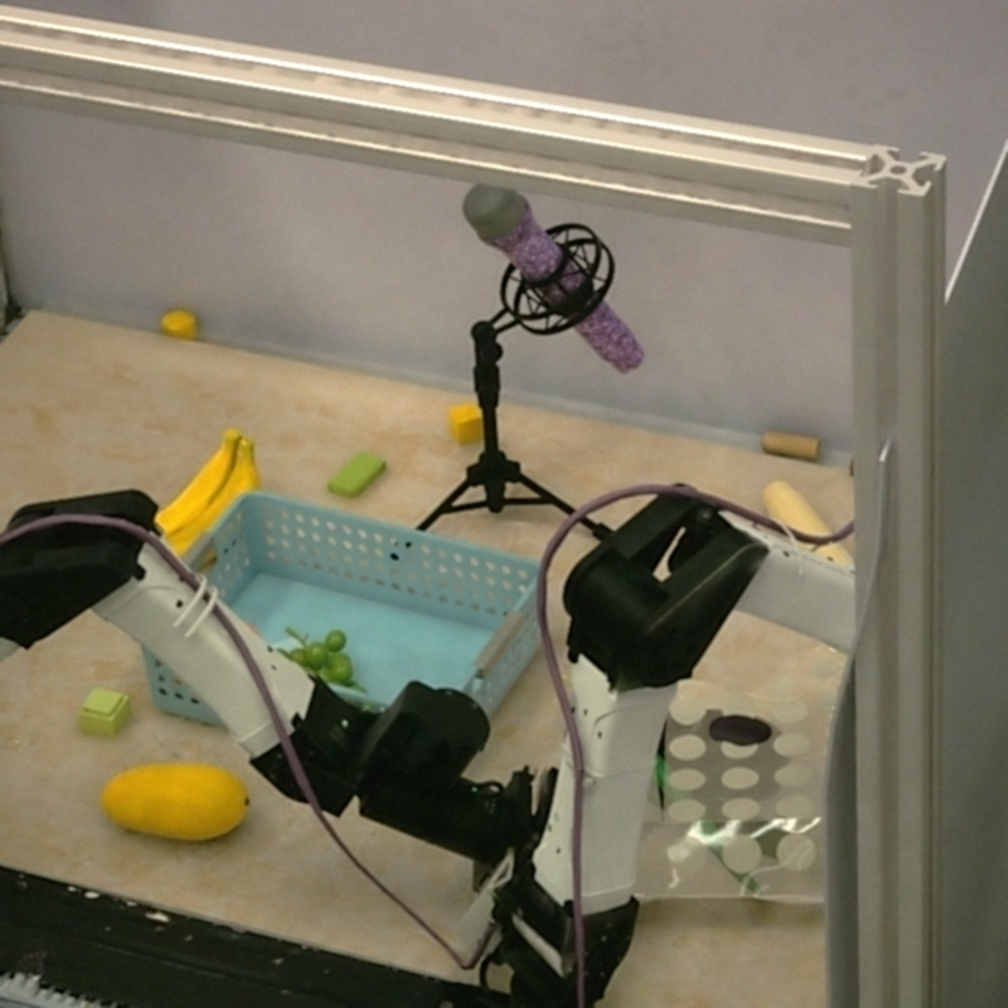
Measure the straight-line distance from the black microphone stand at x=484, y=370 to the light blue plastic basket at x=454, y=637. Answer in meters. 0.23 metres
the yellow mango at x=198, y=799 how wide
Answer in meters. 0.06 metres
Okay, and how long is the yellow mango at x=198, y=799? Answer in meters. 0.12 metres
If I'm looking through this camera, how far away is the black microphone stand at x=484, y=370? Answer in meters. 3.26 metres
